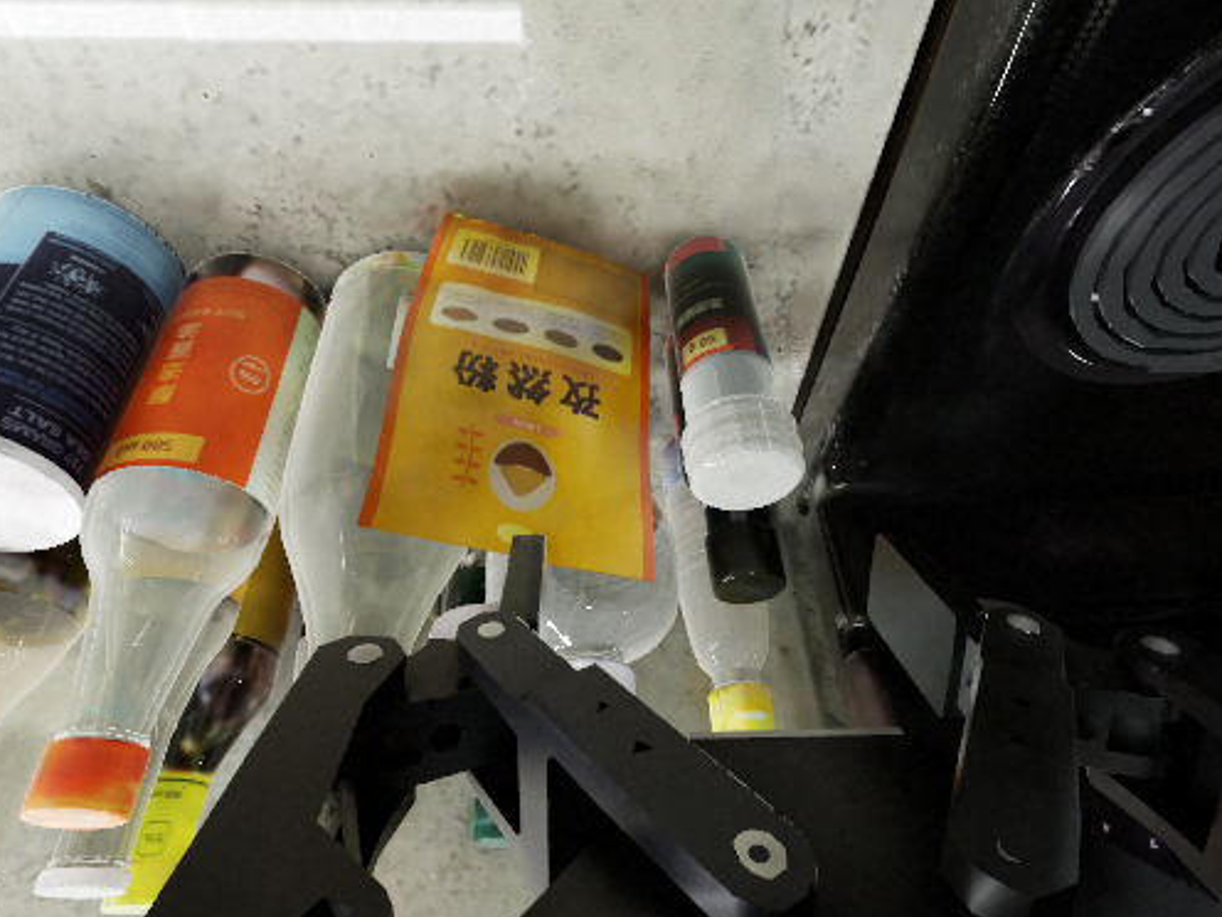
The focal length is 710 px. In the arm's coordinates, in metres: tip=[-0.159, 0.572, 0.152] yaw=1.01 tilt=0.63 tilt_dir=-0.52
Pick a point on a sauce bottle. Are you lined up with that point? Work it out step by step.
Sauce bottle: at (198, 496)
Going straight down, the gripper lands at: (634, 97)
Offset right in the picture ≈ -0.173 m
Offset up in the picture ≈ -0.085 m
Picture right, in the arm's axes = (cos(yaw), sin(yaw)) = (cos(1.01), sin(1.01)) = (0.532, 0.847)
Picture up, in the arm's axes = (-sin(yaw), cos(yaw)) = (-0.847, 0.532)
Move = offset right × picture right + offset up × picture up = -0.173 × (0.532, 0.847) + (-0.085) × (-0.847, 0.532) = (-0.020, -0.192) m
New position = tip + move = (-0.159, 0.572) + (-0.020, -0.192) = (-0.179, 0.380) m
Distance to move = √((-0.020)² + (-0.192)²) = 0.193 m
Lined up (within 0.02 m)? 0.193 ≥ 0.02, so no
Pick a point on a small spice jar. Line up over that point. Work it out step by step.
Small spice jar: at (732, 353)
Going straight down, the gripper lands at: (634, 97)
Offset right in the picture ≈ 0.041 m
Offset up in the picture ≈ -0.067 m
Picture right, in the arm's axes = (cos(yaw), sin(yaw)) = (cos(1.01), sin(1.01)) = (0.532, 0.847)
Picture up, in the arm's axes = (-sin(yaw), cos(yaw)) = (-0.847, 0.532)
Move = offset right × picture right + offset up × picture up = 0.041 × (0.532, 0.847) + (-0.067) × (-0.847, 0.532) = (0.079, -0.001) m
New position = tip + move = (-0.159, 0.572) + (0.079, -0.001) = (-0.080, 0.571) m
Distance to move = √(0.079² + (-0.001)²) = 0.079 m
Lined up before moving (within 0.02 m)? 0.079 ≥ 0.02, so no
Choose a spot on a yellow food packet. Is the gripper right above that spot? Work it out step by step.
Yellow food packet: at (530, 398)
Going straight down, the gripper lands at: (634, 97)
Offset right in the picture ≈ -0.047 m
Offset up in the picture ≈ -0.081 m
Picture right, in the arm's axes = (cos(yaw), sin(yaw)) = (cos(1.01), sin(1.01)) = (0.532, 0.847)
Picture up, in the arm's axes = (-sin(yaw), cos(yaw)) = (-0.847, 0.532)
Move = offset right × picture right + offset up × picture up = -0.047 × (0.532, 0.847) + (-0.081) × (-0.847, 0.532) = (0.044, -0.083) m
New position = tip + move = (-0.159, 0.572) + (0.044, -0.083) = (-0.115, 0.489) m
Distance to move = √(0.044² + (-0.083)²) = 0.094 m
Lined up (within 0.02 m)? 0.094 ≥ 0.02, so no
